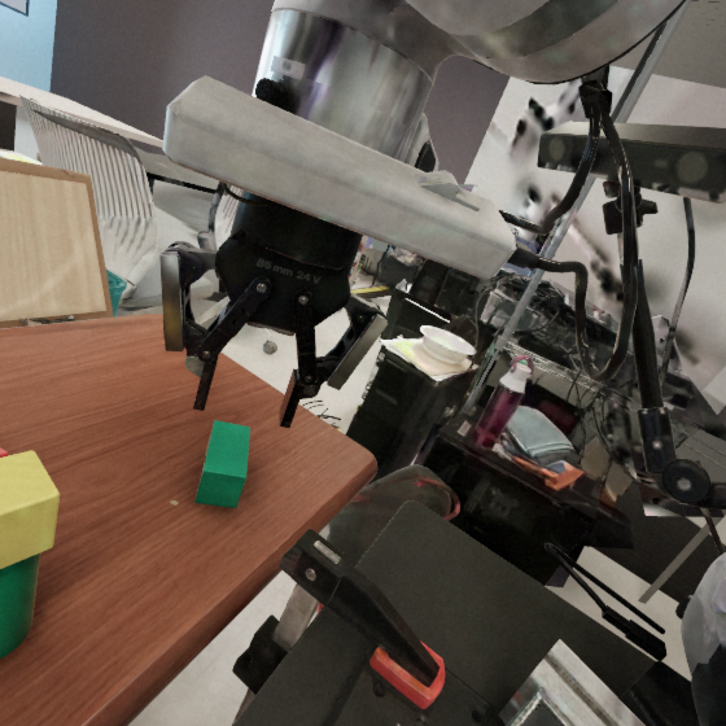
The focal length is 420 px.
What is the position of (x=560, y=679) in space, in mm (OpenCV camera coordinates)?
(102, 164, 227)

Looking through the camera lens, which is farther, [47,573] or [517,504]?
[517,504]

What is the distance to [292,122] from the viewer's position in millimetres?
154

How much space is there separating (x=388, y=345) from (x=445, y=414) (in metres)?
0.37

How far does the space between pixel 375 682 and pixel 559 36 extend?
0.30 meters

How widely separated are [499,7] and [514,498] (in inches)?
46.79

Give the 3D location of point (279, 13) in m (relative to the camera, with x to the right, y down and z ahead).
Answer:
(-0.038, -0.158, 0.183)

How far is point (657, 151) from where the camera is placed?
275 millimetres

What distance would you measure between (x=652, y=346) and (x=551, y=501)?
0.89 m

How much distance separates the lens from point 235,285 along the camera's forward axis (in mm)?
244

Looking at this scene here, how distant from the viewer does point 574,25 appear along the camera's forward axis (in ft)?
0.44

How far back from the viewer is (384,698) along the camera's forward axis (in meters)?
0.23

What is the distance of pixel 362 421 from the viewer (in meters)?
1.47

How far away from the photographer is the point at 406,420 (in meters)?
1.34

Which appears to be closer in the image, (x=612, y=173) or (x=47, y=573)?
(x=47, y=573)

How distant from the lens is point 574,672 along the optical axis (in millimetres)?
235

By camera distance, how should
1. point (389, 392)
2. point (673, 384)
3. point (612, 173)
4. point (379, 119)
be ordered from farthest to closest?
point (389, 392), point (673, 384), point (612, 173), point (379, 119)
